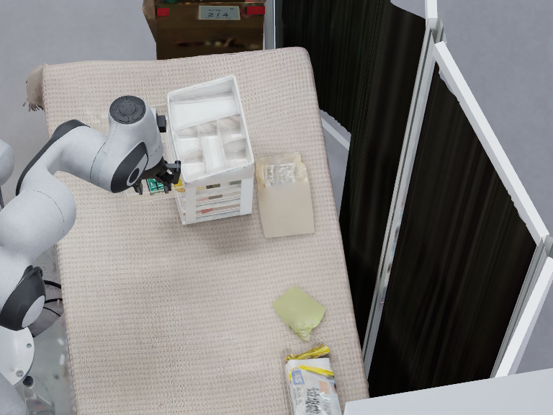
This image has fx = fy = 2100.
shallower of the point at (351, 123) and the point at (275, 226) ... the point at (275, 226)
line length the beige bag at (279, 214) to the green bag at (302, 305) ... 0.2 metres
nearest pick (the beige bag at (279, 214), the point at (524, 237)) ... the point at (524, 237)
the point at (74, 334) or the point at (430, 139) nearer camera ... the point at (430, 139)
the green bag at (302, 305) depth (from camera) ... 4.4 metres
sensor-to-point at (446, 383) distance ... 4.3 metres
